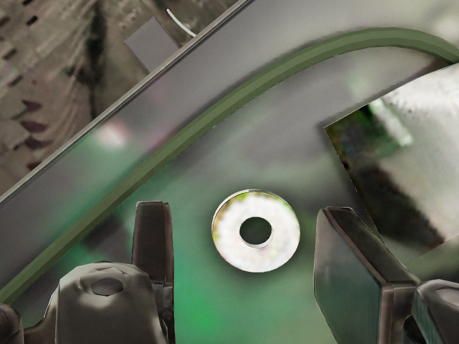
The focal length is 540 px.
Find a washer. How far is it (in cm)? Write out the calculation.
Pixel: (289, 238)
Edges: (211, 230), (299, 230)
Apparent size = 299 - 211 = 88 px
Physical size ~ 2.2 cm
Distance from the camera = focal length * physical size / apparent size = 540 * 2.2 / 88 = 13.5 cm
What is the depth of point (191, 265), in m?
0.140
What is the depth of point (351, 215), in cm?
11.1
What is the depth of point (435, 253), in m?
0.139
